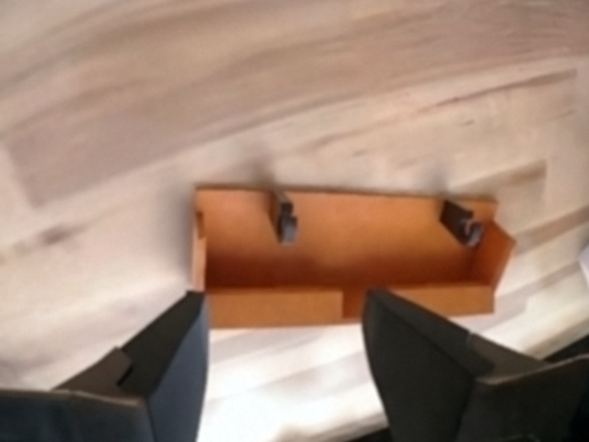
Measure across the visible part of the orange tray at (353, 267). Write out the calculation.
Physical size ≈ 5.9 cm
Edges: (352, 325), (356, 192)
Apparent size = √((356 - 352)² + (325 - 192)²) = 133 px
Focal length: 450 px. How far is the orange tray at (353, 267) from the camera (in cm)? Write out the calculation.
Depth = focal length · physical size / apparent size = 450 · 5.9 / 133 = 20.0 cm
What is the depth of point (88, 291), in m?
0.202
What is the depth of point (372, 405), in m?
0.286
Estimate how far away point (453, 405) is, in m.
0.063
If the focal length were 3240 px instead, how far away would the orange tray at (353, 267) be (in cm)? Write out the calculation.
Depth = focal length · physical size / apparent size = 3240 · 5.9 / 133 = 143.7 cm
